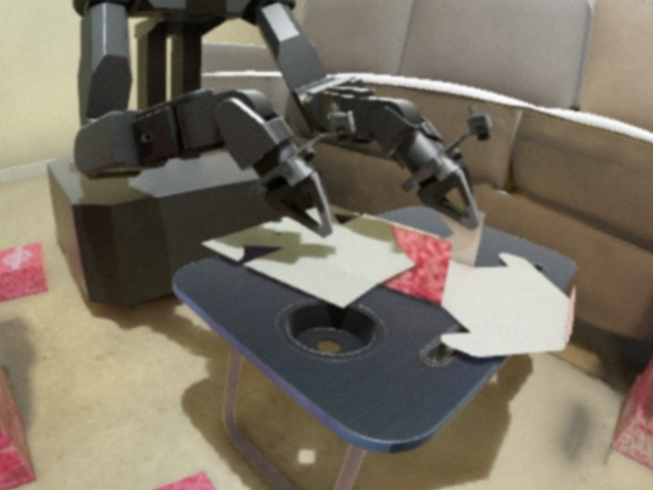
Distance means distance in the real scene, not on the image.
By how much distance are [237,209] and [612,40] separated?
117.7 centimetres

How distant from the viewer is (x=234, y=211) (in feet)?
2.69

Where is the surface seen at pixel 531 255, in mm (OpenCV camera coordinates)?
(334, 15, 599)

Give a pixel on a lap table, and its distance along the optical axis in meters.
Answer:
(397, 383), 0.305 meters

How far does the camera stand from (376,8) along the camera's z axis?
1475 mm

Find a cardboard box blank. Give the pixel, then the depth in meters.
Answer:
[431,272], 0.413 meters

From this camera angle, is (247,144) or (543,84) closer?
(247,144)

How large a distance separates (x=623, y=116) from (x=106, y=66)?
4.189 feet

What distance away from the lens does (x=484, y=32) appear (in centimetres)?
116.5

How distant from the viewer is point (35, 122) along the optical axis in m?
1.64

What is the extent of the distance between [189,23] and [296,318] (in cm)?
81.1

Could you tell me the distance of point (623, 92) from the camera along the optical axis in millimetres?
883

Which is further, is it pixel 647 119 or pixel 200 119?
pixel 647 119

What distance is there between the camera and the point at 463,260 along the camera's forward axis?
0.54 meters

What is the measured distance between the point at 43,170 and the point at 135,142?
1.74 m

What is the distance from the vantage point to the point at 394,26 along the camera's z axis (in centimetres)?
144.3

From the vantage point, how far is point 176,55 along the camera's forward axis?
88.9 centimetres

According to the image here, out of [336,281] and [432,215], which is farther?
[432,215]

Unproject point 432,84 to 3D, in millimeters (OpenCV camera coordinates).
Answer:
(245, -366, 853)
